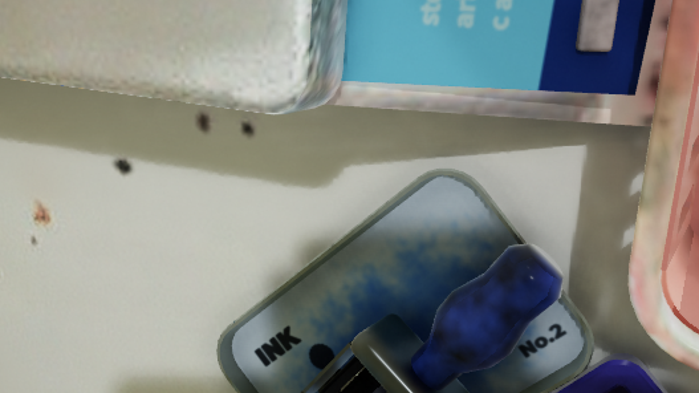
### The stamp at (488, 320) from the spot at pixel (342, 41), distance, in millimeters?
Around 85 millimeters.

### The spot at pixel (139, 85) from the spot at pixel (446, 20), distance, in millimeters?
Around 61 millimeters.

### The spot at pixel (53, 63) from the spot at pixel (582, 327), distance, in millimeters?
Around 145 millimeters.

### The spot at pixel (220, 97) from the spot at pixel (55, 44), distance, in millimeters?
Around 37 millimeters.

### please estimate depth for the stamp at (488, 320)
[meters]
The camera is 0.203 meters from the stamp at (488, 320).

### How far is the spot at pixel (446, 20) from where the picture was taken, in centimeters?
About 16.0 centimeters.

